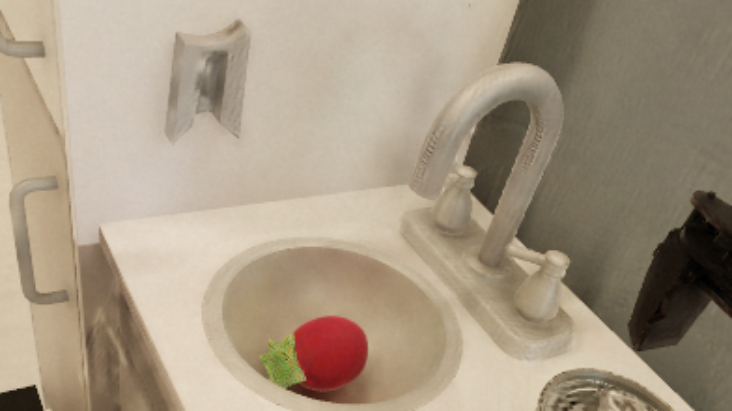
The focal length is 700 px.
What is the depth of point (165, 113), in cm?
41.9
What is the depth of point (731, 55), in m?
0.43
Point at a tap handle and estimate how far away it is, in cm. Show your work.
Location: (544, 292)
Opposite edges: (526, 321), (538, 252)
Span in pixels = sqrt((538 - 526)^2 + (321 - 252)^2) = 70 px
True span ≈ 4.6 cm
Distance from the camera = focal length * true span / span in pixels = 700 * 4.6 / 70 = 46.0 cm
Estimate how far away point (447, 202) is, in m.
0.50
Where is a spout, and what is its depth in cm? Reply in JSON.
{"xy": [505, 75], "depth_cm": 36.2}
